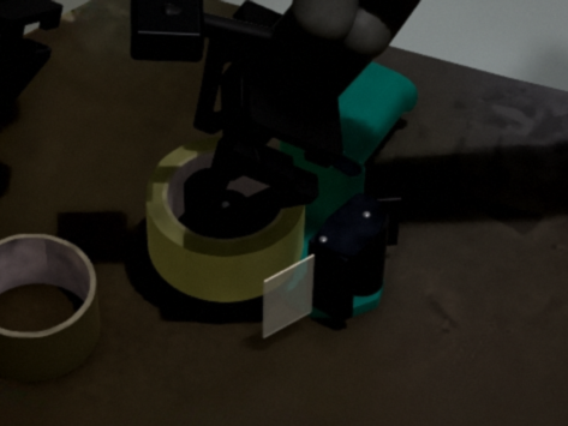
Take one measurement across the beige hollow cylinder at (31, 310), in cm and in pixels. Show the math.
True size ≈ 9.6 cm
Opposite edges: (22, 234), (41, 380)
Size in pixels = √((41 - 22)² + (380 - 234)²) = 147 px
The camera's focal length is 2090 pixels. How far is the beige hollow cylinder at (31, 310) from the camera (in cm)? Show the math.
Distance from the camera = focal length × true size / size in pixels = 2090 × 9.6 / 147 = 136.5 cm
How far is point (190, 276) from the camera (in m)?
1.323
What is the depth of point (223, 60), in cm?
129.0
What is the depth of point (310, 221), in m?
1.399
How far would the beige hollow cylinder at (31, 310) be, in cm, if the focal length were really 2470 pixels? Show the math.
Distance from the camera = focal length × true size / size in pixels = 2470 × 9.6 / 147 = 161.3 cm
